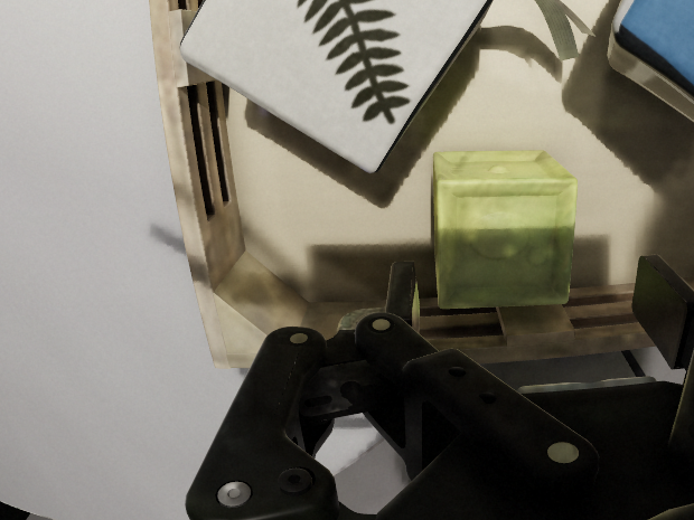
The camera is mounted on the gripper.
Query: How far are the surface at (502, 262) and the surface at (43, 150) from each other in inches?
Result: It's about 10.0 inches.
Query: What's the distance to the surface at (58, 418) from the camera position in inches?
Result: Depth: 13.8 inches.
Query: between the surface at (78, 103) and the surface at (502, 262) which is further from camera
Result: The surface at (78, 103) sits farther back.
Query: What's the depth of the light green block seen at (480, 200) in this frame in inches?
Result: 7.4 inches from the camera.
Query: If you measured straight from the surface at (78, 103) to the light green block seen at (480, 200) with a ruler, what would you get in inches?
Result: Looks like 8.5 inches.
